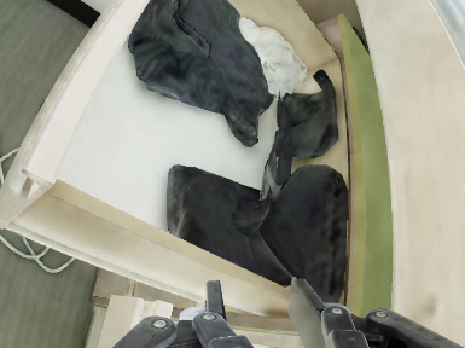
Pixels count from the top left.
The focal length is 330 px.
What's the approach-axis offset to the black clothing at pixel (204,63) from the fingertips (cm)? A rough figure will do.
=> About 36 cm along the axis.
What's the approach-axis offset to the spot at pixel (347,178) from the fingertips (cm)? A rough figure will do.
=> About 38 cm along the axis.
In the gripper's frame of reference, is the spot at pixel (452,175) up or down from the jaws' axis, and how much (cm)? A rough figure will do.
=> Move 6 cm up.
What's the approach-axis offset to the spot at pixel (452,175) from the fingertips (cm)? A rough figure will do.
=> About 7 cm along the axis.
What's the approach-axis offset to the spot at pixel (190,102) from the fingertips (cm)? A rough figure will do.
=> About 35 cm along the axis.
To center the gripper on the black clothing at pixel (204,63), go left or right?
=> From what I can see, left.
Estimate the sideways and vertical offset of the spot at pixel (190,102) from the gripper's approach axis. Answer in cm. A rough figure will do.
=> Move 4 cm left and 14 cm up.
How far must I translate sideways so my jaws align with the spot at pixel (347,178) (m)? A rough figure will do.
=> 0.24 m right, roughly.
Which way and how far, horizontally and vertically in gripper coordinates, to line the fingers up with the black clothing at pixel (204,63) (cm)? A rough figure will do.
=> Move 2 cm left and 20 cm up.
